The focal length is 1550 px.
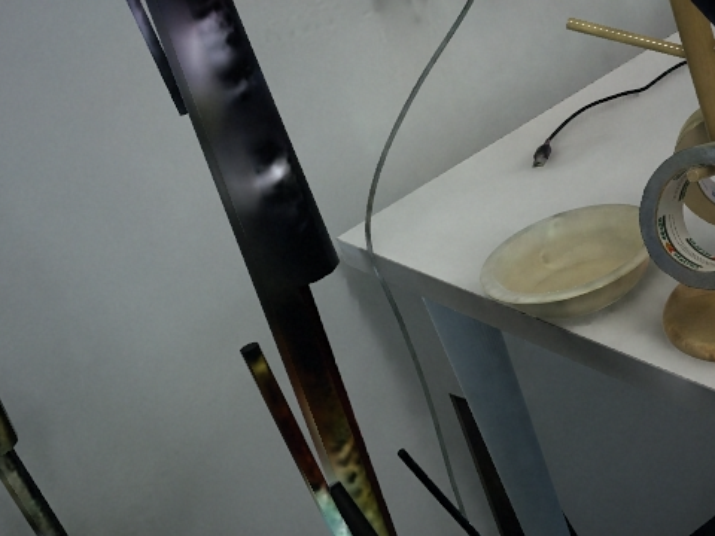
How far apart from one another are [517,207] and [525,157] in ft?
0.387

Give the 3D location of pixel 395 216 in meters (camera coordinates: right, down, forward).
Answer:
(0.039, -0.053, 1.610)

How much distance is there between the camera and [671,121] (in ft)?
5.152

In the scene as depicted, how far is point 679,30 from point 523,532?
2.633 feet

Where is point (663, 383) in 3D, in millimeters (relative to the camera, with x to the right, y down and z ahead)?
(233, 88, 1187)

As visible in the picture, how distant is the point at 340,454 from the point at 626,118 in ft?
2.624

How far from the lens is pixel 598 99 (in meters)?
1.690

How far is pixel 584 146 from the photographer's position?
5.224ft

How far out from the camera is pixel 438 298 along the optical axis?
1468mm

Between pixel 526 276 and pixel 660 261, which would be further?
pixel 526 276

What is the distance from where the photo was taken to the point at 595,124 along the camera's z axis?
5.357 ft

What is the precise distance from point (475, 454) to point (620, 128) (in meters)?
0.401

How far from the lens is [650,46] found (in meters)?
1.126

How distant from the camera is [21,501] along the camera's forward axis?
4.414 feet

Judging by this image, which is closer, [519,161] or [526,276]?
[526,276]

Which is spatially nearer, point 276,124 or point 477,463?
point 276,124

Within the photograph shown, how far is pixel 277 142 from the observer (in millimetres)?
845
